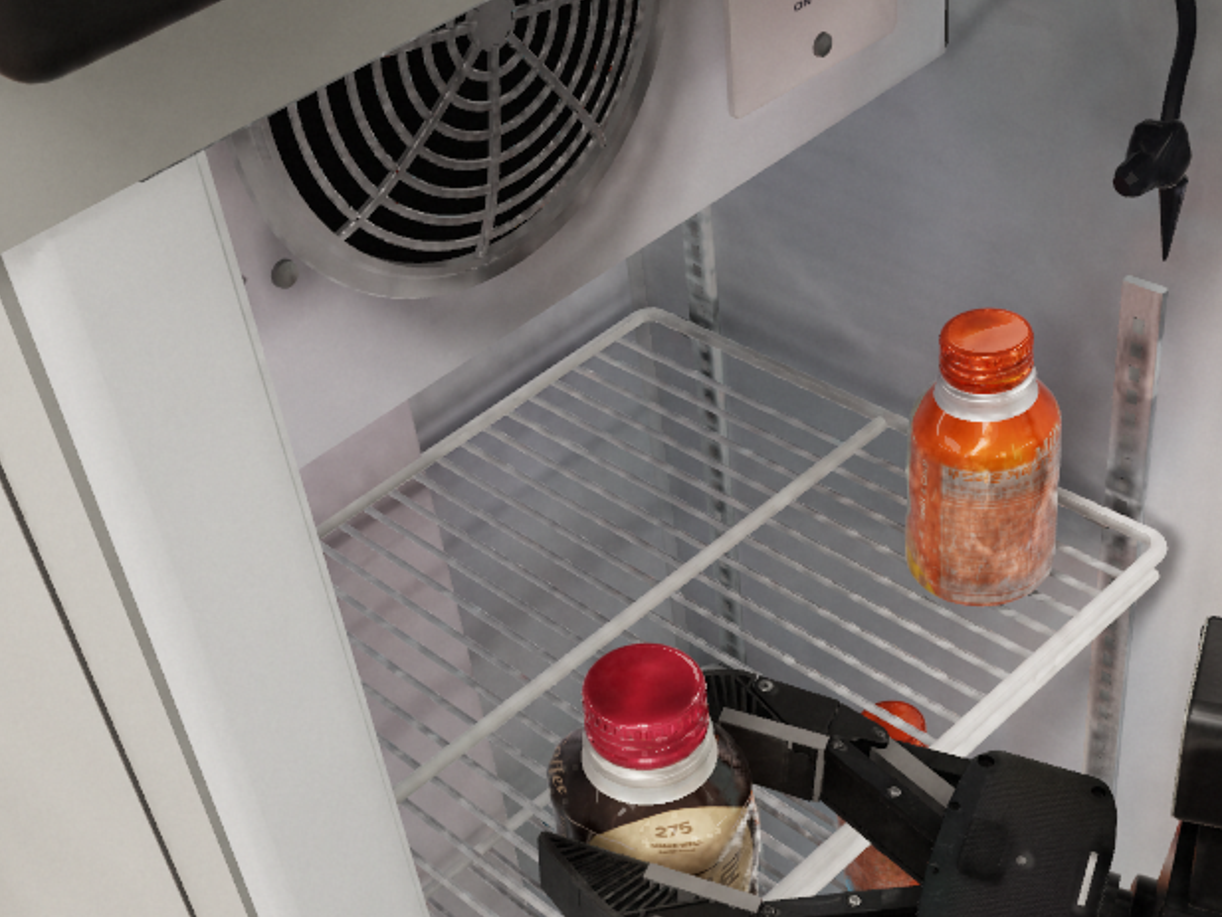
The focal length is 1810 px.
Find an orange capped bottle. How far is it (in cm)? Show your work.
Location: (969, 498)
Edges: (907, 486), (1057, 486)
Span in the image = 1057 − 907 = 150 px
Physical span ≈ 6.3 cm
Distance = focal length × physical span / span in the image = 1810 × 6.3 / 150 = 76.0 cm
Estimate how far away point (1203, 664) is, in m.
0.454
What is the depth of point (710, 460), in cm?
92.5
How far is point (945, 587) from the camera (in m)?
0.808
